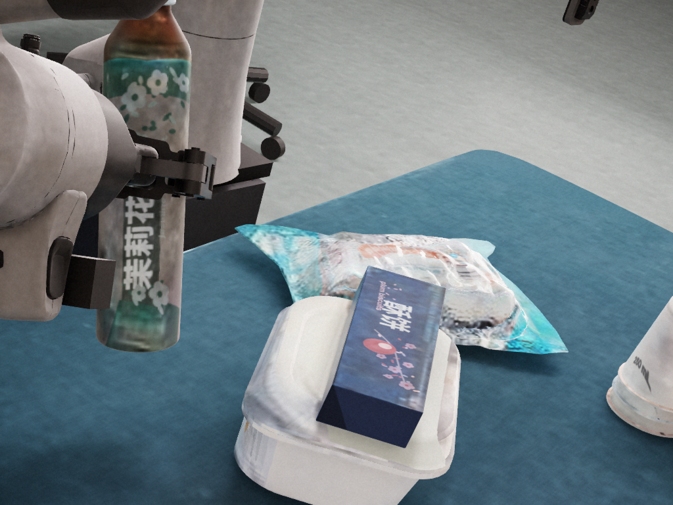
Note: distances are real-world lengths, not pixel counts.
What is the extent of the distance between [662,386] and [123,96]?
50.6 cm

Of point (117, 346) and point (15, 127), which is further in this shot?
point (117, 346)

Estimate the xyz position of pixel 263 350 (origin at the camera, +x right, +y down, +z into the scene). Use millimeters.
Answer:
(-49, 66, 921)

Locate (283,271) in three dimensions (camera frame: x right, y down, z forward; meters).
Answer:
(-0.044, 0.016, 1.131)

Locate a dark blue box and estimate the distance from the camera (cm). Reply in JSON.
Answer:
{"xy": [394, 354], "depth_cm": 87.8}

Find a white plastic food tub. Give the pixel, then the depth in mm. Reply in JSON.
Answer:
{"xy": [275, 454], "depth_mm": 869}

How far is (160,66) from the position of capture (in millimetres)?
799

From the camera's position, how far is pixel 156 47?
2.617 feet

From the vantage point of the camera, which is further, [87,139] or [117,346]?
[117,346]

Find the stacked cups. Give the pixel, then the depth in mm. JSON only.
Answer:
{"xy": [637, 423], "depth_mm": 1088}

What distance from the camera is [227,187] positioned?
51.23 inches

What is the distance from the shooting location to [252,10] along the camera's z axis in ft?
4.011

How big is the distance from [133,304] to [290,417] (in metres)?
0.120

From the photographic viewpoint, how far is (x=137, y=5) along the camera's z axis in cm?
56.7

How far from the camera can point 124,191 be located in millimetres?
762

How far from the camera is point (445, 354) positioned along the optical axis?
953 mm

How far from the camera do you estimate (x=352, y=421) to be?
2.736 ft

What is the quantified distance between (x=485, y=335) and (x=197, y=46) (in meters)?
0.362

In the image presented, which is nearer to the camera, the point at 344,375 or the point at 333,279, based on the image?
the point at 344,375

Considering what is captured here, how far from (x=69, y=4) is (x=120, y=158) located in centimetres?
15.6
